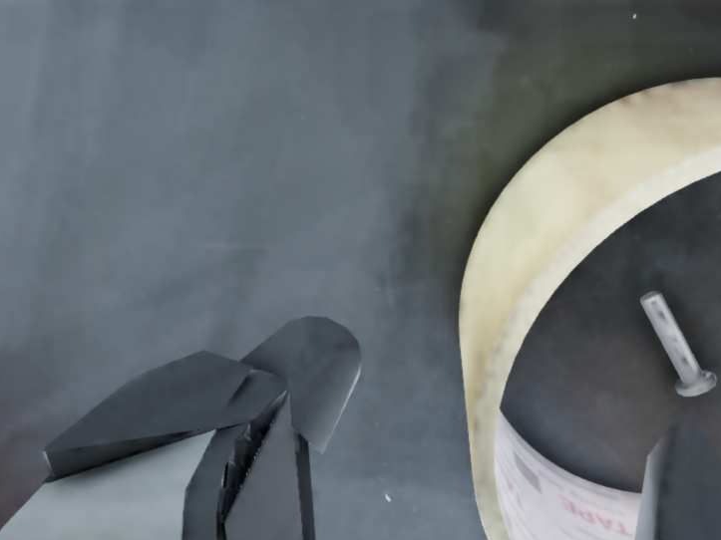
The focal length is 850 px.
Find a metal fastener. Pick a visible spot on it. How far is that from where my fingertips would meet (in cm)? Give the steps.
Where the fingertips would meet: pixel (489, 469), depth: about 11.2 cm
Metal fastener: pixel (691, 373), depth: about 16.2 cm
Ahead = object depth - fingertip depth = 16.2 - 11.2 = 5.0 cm
Right of the fingertips: about 4.2 cm
Down from the fingertips: about -0.8 cm
Distance = sqrt(ahead^2 + right^2 + down^2) = sqrt(5.0^2 + 4.2^2 + (-0.8)^2) = 6.6 cm
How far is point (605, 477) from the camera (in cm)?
17.5
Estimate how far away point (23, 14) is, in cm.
14.5
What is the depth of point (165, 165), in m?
0.154
